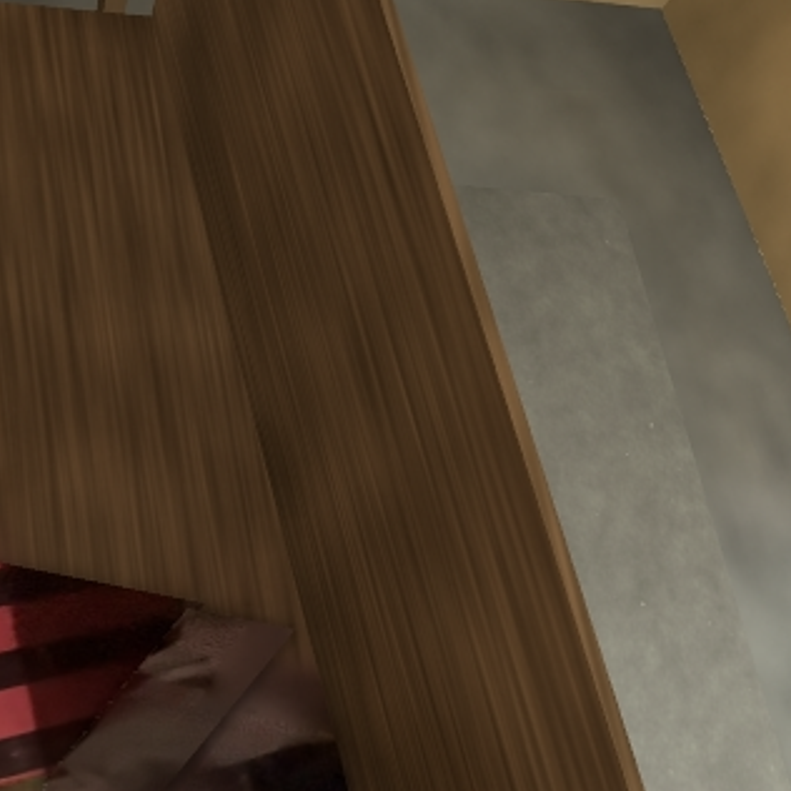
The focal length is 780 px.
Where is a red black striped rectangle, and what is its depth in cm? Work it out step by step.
Position in the image: (36, 684)
Edge pixels: (38, 778), (78, 578)
Apparent size = sqrt((78 - 38)**2 + (778 - 578)**2) = 204 px
Real size ~ 19.3 cm
Depth = focal length * real size / apparent size = 780 * 19.3 / 204 = 73.8 cm
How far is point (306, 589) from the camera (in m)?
0.858
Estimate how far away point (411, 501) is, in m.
0.630
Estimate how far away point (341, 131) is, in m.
0.634
